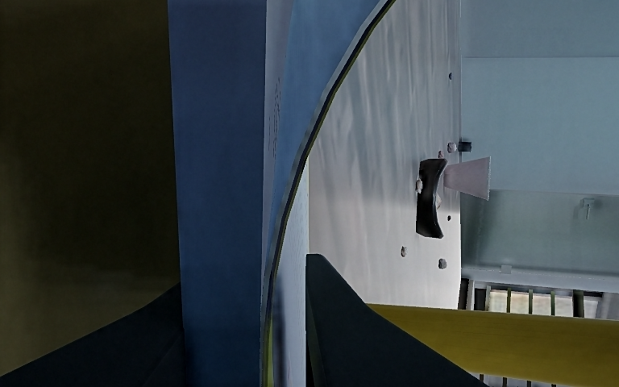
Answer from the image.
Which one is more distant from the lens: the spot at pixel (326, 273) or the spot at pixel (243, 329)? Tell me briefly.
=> The spot at pixel (326, 273).
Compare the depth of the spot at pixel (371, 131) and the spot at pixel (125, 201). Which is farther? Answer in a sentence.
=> The more distant is the spot at pixel (371, 131).
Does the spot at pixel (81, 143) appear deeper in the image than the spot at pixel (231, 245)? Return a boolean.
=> True
